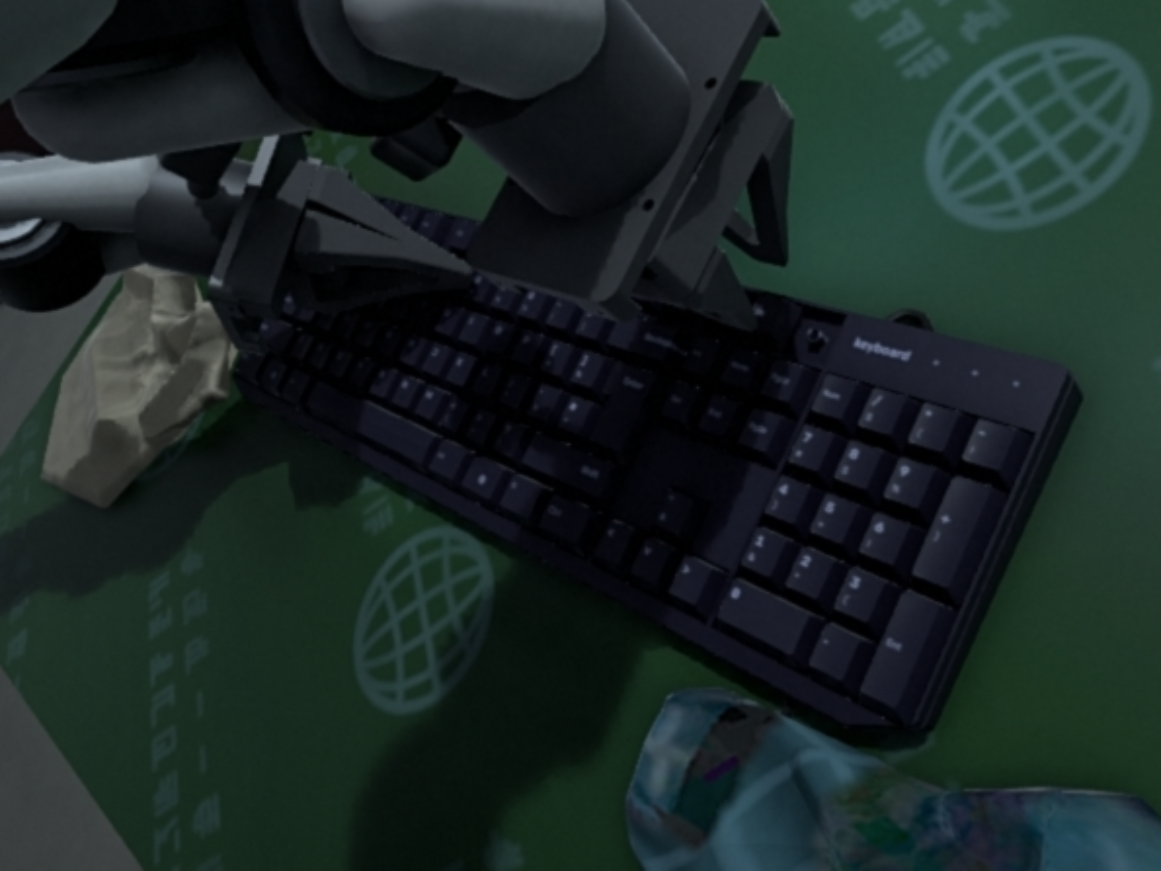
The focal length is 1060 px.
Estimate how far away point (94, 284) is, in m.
0.50
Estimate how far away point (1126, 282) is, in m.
0.35
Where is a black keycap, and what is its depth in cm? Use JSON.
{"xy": [777, 317], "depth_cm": 39.4}
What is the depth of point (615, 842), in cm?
37.4
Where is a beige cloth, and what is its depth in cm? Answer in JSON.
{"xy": [120, 370], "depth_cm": 67.7}
